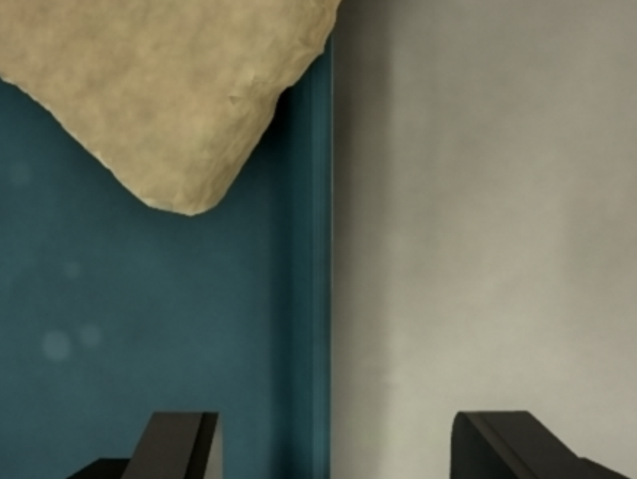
- point <150, 188> observed depth: 4 inches
- Distance (point <23, 470>, point <150, 188>): 3 inches
- point <258, 64> to point <109, 210> straight line: 2 inches
- point <268, 306> to point <278, 76> dist: 2 inches
- point <109, 210> camera range: 5 inches
- estimated depth of point <314, 351>: 5 inches
- point <258, 64> depth from viewpoint: 4 inches
- depth at point <278, 76>: 4 inches
